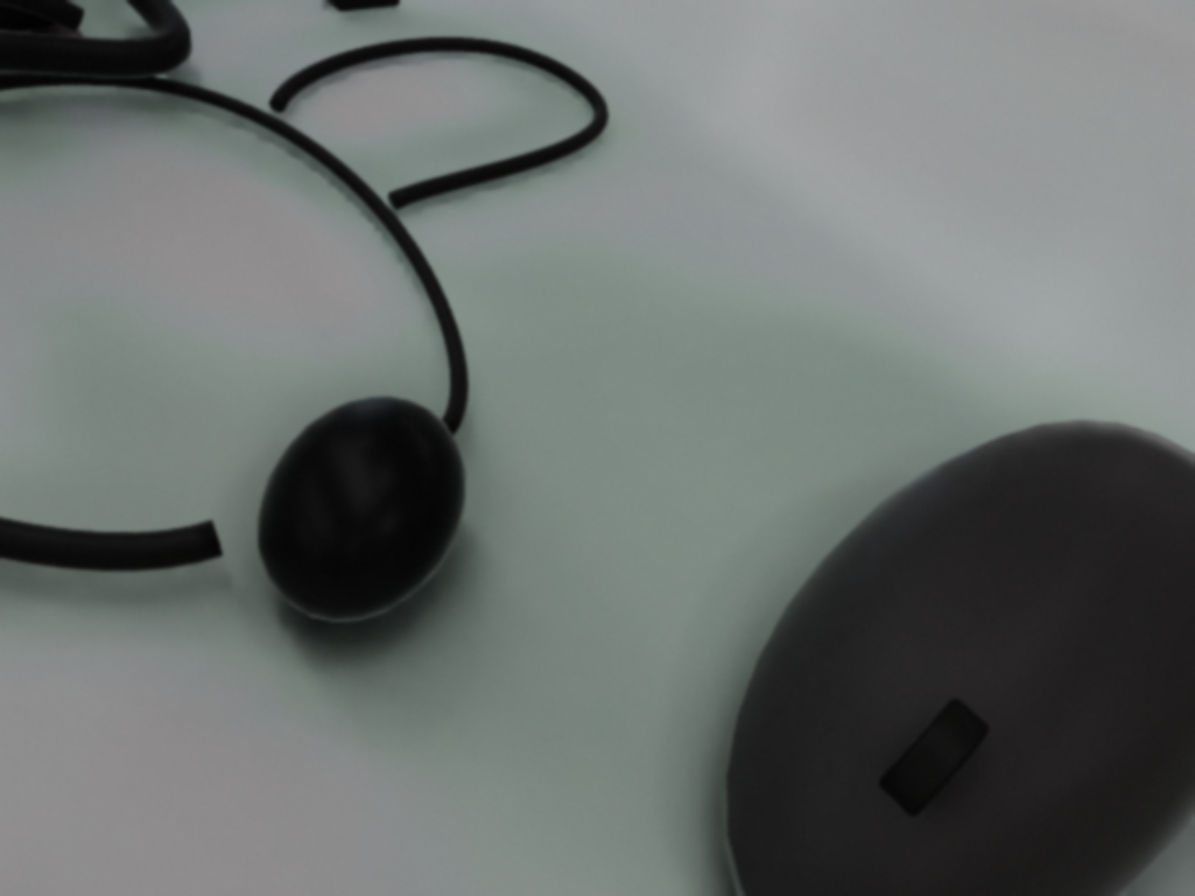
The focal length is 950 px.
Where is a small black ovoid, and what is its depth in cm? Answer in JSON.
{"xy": [363, 523], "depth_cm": 13.4}
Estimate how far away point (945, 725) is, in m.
0.117
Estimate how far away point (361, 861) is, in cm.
12.4
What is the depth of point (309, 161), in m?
0.237
